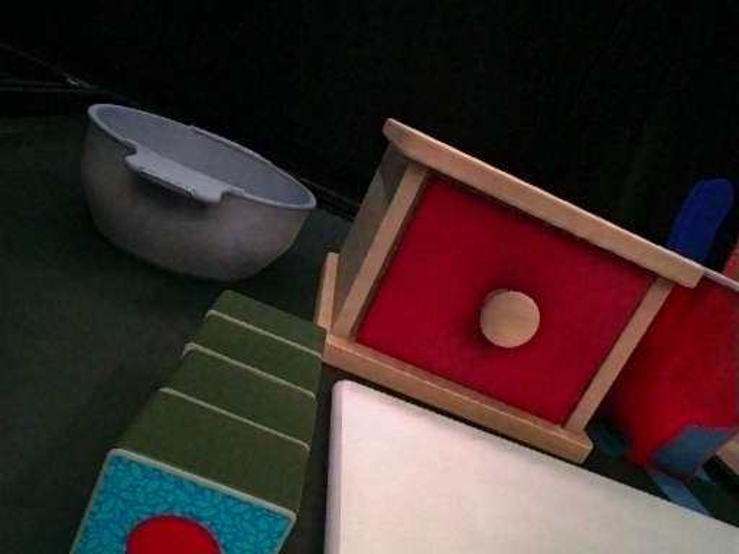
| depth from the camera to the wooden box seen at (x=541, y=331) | 25.6 centimetres |
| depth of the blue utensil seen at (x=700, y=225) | 33.4 centimetres |
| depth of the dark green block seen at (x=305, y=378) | 15.2 centimetres |
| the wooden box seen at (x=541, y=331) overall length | 15.6 centimetres |
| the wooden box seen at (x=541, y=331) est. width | 10.8 centimetres |
